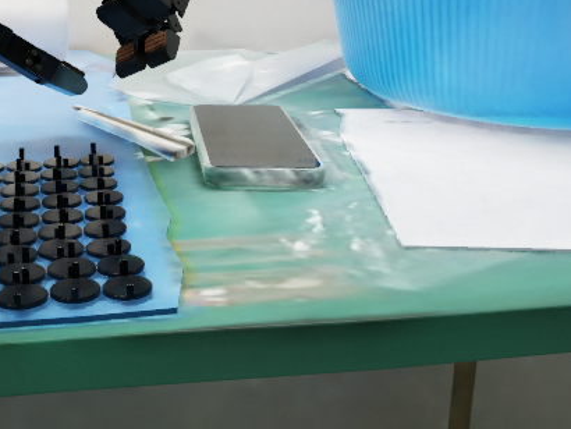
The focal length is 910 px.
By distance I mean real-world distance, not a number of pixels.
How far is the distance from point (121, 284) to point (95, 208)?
10.1 centimetres

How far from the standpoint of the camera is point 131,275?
419 millimetres

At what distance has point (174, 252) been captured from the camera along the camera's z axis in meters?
0.455

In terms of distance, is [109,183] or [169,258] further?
[109,183]

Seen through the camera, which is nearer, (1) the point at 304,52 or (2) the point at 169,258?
(2) the point at 169,258

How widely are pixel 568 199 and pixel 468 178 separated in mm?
64

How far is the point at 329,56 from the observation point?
2.975 feet

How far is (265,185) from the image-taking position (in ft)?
1.847

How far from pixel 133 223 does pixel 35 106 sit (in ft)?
0.890

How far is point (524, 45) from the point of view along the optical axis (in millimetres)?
659

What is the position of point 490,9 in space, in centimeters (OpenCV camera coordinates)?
(14.8, -14.8, 65.4)

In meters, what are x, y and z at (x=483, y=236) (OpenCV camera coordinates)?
(0.107, 0.011, 0.497)

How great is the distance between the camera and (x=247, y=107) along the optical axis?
70.0cm

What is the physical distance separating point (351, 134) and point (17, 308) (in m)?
0.350

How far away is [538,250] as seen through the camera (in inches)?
19.06

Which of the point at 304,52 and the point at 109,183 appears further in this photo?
the point at 304,52

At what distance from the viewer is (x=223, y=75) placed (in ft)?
2.620
